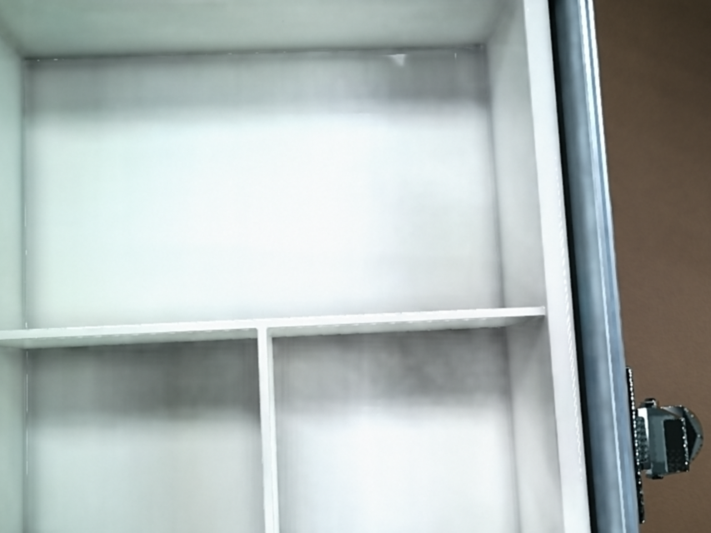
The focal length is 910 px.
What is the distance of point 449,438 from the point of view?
9.54 inches

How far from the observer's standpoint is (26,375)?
0.24 m

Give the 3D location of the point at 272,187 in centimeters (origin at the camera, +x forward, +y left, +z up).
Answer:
(24.7, 2.3, 2.1)

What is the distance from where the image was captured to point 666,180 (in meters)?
0.34

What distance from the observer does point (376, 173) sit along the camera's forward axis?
250mm

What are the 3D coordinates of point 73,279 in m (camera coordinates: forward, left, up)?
(0.241, 0.075, -0.003)

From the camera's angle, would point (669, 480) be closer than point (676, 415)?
No

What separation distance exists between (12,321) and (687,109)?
0.818 feet

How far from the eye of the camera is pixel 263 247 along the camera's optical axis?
0.24 m

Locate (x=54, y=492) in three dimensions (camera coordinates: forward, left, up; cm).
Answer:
(23.4, 7.8, -5.8)

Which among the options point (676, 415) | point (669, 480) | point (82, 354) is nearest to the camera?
point (676, 415)

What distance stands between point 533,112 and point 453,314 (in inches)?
2.03

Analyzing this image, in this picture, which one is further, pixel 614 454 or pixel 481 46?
pixel 481 46

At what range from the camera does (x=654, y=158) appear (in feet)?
1.11

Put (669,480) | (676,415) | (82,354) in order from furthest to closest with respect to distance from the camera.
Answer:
(669,480) → (82,354) → (676,415)

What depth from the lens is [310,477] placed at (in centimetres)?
23.8

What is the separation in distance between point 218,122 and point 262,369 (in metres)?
0.08

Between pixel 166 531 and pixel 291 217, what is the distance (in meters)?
0.09

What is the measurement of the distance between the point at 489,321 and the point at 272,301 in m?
0.06

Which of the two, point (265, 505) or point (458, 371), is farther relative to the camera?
point (458, 371)

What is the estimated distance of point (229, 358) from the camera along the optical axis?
24.1 centimetres

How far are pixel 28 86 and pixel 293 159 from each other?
0.07 meters

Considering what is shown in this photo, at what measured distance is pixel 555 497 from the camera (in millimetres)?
208
